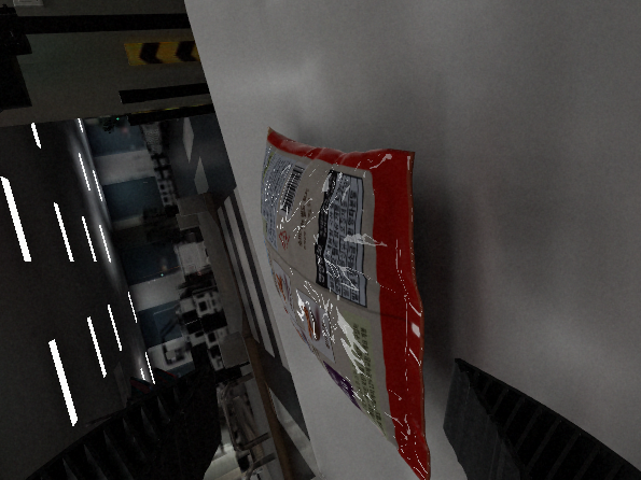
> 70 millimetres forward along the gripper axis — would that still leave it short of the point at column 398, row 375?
no
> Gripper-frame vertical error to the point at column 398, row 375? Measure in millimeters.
42 down
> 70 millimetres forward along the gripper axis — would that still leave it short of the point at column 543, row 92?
no
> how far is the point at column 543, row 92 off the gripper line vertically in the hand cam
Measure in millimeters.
78 up
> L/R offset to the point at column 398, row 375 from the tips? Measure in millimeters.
29 right
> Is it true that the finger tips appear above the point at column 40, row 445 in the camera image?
yes
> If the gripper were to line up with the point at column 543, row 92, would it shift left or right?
right
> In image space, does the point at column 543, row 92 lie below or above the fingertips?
above
